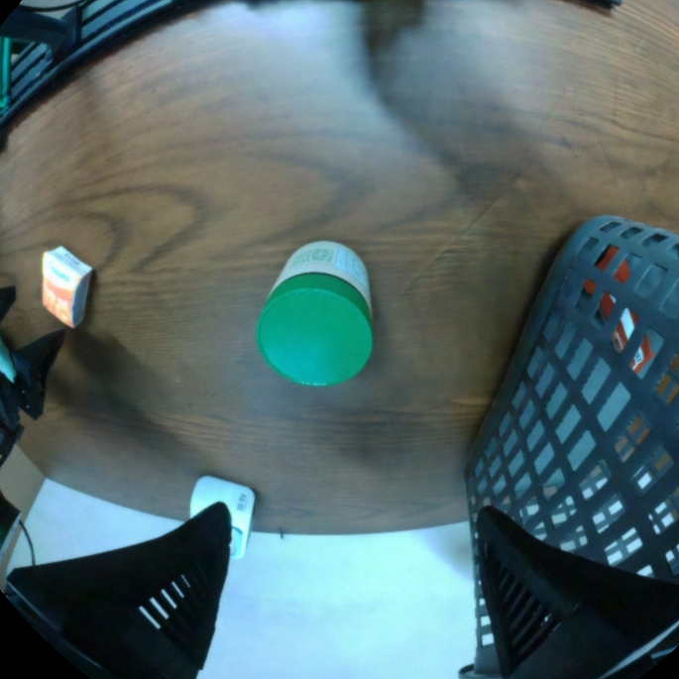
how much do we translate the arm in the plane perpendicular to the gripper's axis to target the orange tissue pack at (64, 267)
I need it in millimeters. left 274mm, up 96mm
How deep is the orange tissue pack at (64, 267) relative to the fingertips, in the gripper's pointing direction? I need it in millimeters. 126mm
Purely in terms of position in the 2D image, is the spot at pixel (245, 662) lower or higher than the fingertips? lower
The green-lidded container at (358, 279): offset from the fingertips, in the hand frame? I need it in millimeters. right 1mm, up 77mm, forward 114mm
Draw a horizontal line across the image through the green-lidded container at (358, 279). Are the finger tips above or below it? below
